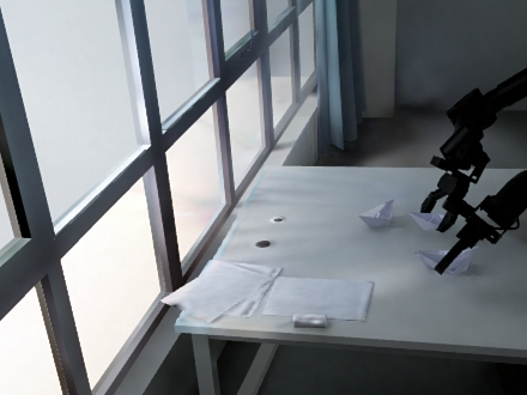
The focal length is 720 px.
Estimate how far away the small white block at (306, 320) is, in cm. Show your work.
Real size ≈ 9.5 cm
Opposite edges: (292, 320), (326, 320)
Size in pixels = 326 − 292 = 34 px
Depth = focal length × real size ÷ size in pixels = 720 × 9.5 ÷ 34 = 201.2 cm
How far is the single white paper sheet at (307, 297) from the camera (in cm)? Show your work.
Real size ≈ 29.1 cm
Opposite edges: (269, 295), (368, 301)
Size in pixels = √((368 − 269)² + (301 − 295)²) = 99 px
Depth = focal length × real size ÷ size in pixels = 720 × 29.1 ÷ 99 = 211.6 cm
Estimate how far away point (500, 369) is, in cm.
267.2
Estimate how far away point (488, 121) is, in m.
2.447
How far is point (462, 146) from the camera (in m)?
2.210
